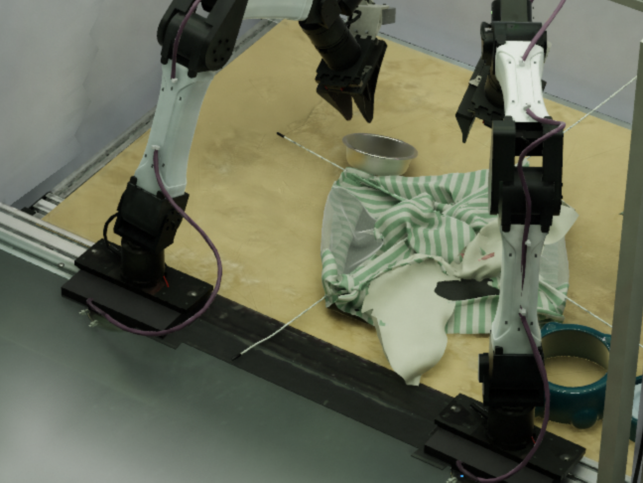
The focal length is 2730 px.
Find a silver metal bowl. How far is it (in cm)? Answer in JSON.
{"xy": [373, 162], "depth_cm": 412.1}
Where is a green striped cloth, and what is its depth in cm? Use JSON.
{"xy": [409, 252], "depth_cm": 399.2}
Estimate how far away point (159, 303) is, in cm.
389.2
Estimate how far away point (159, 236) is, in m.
3.86
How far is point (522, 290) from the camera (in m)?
3.55
